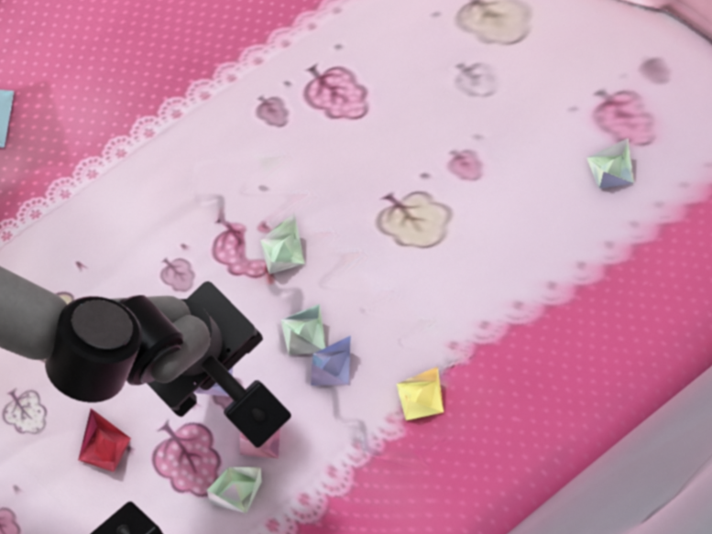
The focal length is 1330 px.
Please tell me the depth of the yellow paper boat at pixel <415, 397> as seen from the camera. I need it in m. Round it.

1.3

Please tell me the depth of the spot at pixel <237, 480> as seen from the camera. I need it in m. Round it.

1.2

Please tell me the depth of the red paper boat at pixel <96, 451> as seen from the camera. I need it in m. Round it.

1.2

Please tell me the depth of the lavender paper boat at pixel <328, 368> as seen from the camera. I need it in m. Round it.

1.3

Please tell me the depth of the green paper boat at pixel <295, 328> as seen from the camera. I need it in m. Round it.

1.3

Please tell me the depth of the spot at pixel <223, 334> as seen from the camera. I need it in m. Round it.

1.1

